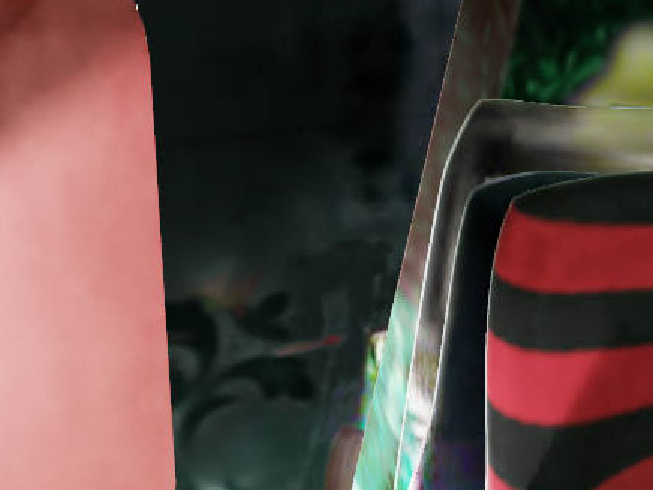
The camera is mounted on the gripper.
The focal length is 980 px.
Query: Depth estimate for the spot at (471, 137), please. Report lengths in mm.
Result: Depth: 212 mm.
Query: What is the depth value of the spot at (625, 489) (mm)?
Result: The camera is 195 mm from the spot at (625, 489).
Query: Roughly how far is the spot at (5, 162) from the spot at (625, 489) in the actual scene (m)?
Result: The distance is about 0.382 m.
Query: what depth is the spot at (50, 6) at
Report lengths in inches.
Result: About 18.7 in from the camera.
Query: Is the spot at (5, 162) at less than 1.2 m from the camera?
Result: Yep
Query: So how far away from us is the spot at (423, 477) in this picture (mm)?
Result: 214 mm from the camera.
